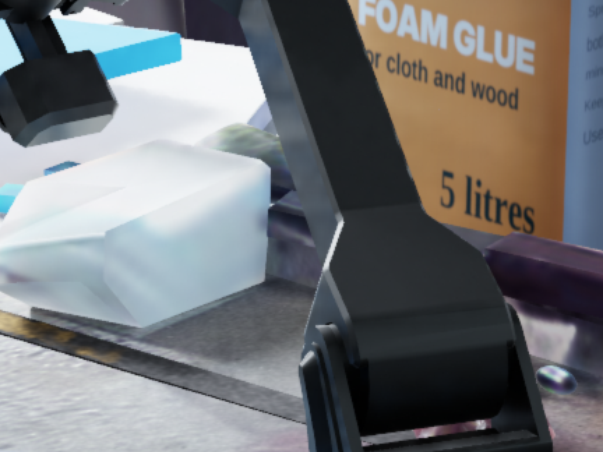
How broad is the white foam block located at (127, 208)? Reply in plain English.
The width of the white foam block located at (127, 208) is 0.4 ft.

